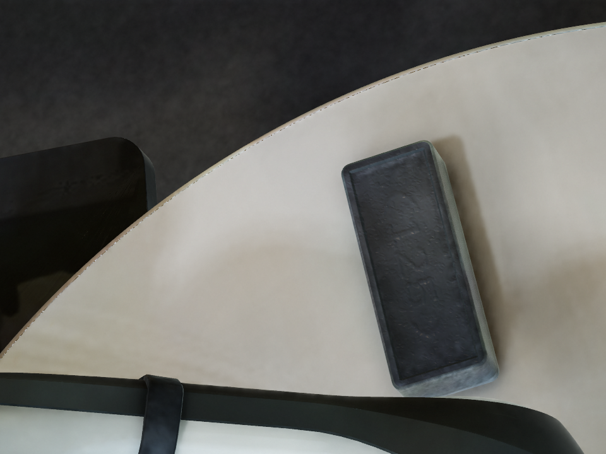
- Between the spot at pixel (15,65) and the spot at pixel (344,196), what's closest to the camera?
- the spot at pixel (344,196)
- What is the distance between the camera and the spot at pixel (471,89)? (Unit: cm) No need to be exact. Say it as you would aloud.
- one hundred forty-nine centimetres
- What's the straight distance from the dark grey block at (421,336) over to the spot at pixel (603,401)? (Unit: cm) No need to be exact. Say it as you would aloud.
- ten centimetres
- If I'm looking through this camera, how far away is the dark grey block at (421,336)? (Unit: cm) No need to be exact. Say it as you would aloud.
- one hundred forty-two centimetres
